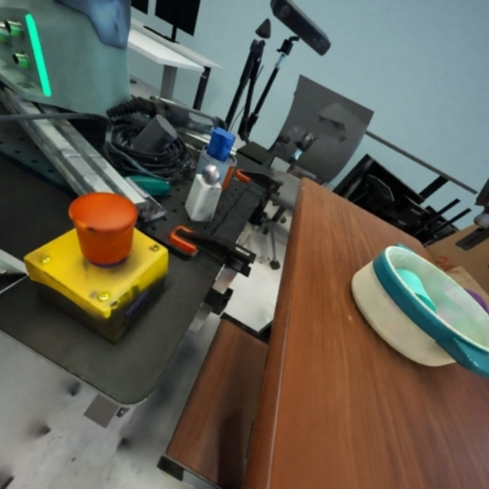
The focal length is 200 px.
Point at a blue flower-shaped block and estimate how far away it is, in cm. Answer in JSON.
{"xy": [222, 138], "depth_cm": 32.9}
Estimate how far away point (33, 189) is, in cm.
24.3
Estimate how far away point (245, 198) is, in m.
0.425
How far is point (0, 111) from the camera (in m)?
0.304
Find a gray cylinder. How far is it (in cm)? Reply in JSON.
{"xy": [153, 143], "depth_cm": 32.4}
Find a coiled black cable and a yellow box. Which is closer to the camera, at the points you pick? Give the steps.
Coiled black cable: at (124, 132), depth ≈ 33.1 cm
Yellow box: at (109, 255), depth ≈ 13.7 cm
Depths: 13.7 < 33.1
Answer: yellow box
